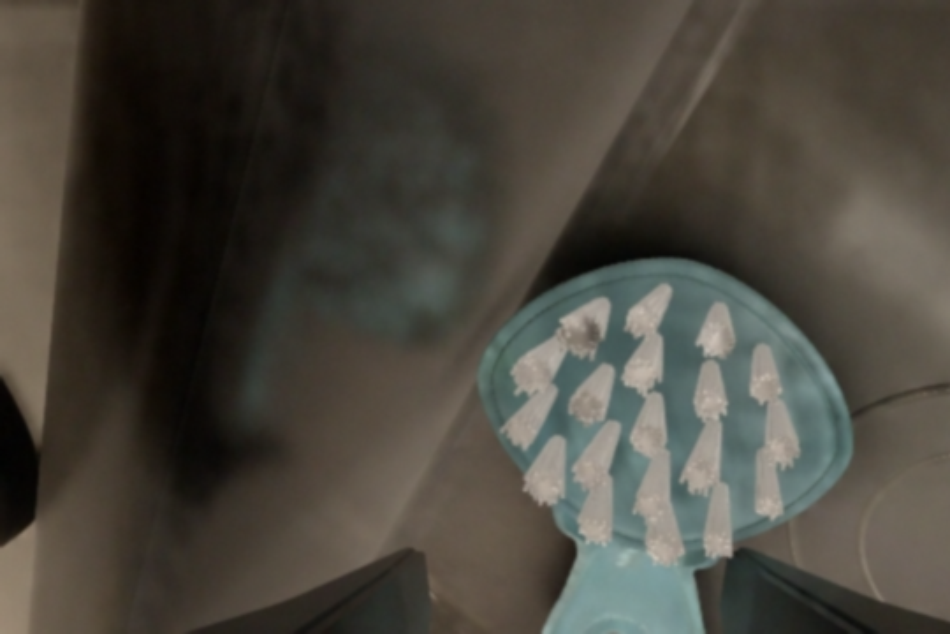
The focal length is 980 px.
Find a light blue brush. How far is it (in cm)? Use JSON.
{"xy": [690, 428], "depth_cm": 11.5}
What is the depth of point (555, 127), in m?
0.085
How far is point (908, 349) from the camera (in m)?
0.113
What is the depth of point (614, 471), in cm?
11.9
